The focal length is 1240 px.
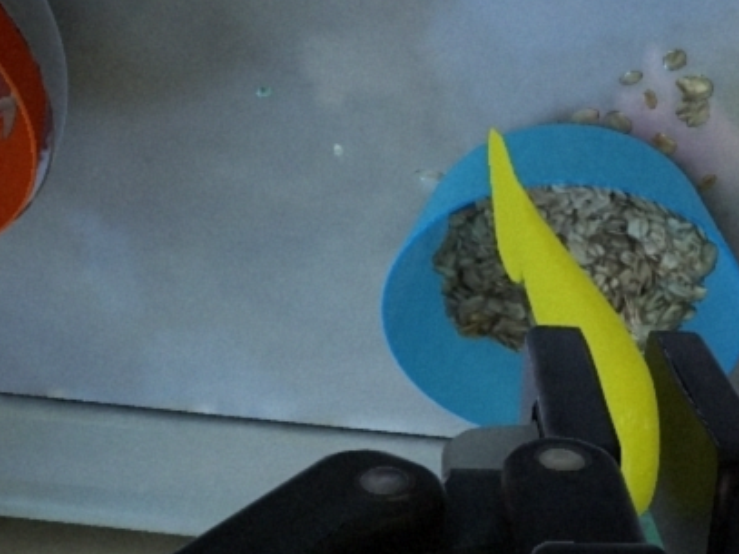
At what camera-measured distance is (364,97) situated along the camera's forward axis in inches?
16.19

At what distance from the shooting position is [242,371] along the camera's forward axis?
1.693ft

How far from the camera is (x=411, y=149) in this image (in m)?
0.423

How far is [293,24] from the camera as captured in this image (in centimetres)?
39.7

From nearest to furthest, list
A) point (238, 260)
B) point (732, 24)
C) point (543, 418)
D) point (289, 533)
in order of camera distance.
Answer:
point (289, 533), point (543, 418), point (732, 24), point (238, 260)

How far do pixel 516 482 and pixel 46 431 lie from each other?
0.475 metres

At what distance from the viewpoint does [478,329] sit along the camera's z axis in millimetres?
455

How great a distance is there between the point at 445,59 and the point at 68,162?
0.146m

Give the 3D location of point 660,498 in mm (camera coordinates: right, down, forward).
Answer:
(37, 28, 157)

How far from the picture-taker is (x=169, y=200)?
45.5cm

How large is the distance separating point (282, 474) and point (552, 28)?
0.262 m

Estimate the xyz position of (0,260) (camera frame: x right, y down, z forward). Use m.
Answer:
(-0.145, -0.006, 0.491)

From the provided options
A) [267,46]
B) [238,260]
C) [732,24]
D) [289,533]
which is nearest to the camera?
[289,533]

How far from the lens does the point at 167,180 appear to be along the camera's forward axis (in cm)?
44.8

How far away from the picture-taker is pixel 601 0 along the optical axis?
377 mm

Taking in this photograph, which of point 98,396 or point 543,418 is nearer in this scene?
point 543,418

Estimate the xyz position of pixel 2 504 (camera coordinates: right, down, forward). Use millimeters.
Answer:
(-177, 109, 603)

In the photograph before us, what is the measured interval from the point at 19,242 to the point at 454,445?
37.5 cm

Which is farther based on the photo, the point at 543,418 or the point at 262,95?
the point at 262,95

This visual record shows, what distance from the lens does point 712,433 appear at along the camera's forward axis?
137 mm

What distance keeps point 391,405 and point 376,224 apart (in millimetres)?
101

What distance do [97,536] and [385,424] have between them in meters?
0.226

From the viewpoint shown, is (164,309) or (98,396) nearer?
(164,309)
